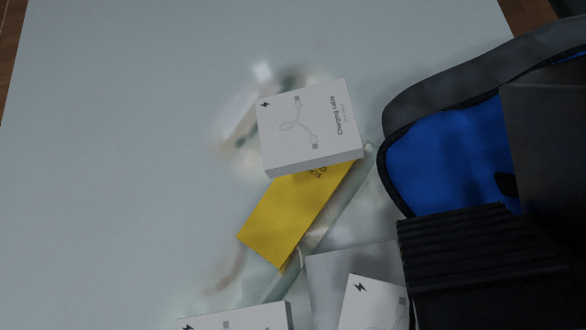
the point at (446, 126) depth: 28 cm
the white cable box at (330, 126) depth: 32 cm
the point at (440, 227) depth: 15 cm
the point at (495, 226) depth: 14 cm
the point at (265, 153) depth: 32 cm
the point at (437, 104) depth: 32 cm
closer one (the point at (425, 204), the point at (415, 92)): The point at (425, 204)
